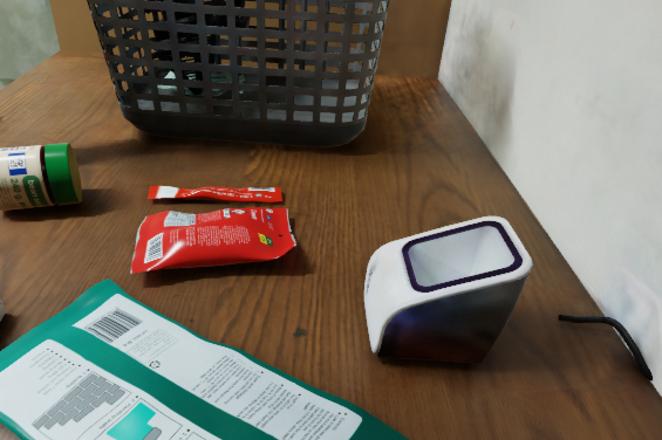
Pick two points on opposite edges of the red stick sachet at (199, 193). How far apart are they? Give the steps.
Real size ≈ 15.2 cm
Edges: (148, 193), (280, 195)
Size in the image = √((280 - 148)² + (195 - 193)²) = 132 px
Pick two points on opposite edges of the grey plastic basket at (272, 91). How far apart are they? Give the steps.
Real size ≈ 35.1 cm
Edges: (108, 73), (374, 73)
Size in the image = 374 - 108 = 266 px
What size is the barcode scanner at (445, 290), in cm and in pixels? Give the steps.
Real size ≈ 12.8 cm
Edges: (364, 290), (522, 290)
Size in the image = 522 - 364 = 158 px
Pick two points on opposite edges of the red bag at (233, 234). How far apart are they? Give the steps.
Real size ≈ 15.6 cm
Edges: (135, 243), (290, 229)
Size in the image = √((290 - 135)² + (243 - 229)²) = 156 px
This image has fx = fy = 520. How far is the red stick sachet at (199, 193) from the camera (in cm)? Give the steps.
Distance = focal length · real size / size in the image = 520 · 15.2 / 132 = 59.9 cm
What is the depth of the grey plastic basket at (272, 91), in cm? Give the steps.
Distance = focal length · real size / size in the image = 520 · 35.1 / 266 = 68.6 cm
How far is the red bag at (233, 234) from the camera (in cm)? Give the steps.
Distance = focal length · real size / size in the image = 520 · 15.6 / 156 = 52.0 cm
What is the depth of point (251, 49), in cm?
65.5
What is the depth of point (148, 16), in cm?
106.3
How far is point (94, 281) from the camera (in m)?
0.480
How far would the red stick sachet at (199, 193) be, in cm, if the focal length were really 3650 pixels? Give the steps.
Distance = focal length · real size / size in the image = 3650 · 15.2 / 132 = 420.3 cm
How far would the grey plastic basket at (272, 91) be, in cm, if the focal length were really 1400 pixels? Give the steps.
Distance = focal length · real size / size in the image = 1400 · 35.1 / 266 = 184.7 cm
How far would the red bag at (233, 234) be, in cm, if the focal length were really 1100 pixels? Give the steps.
Distance = focal length · real size / size in the image = 1100 · 15.6 / 156 = 110.0 cm
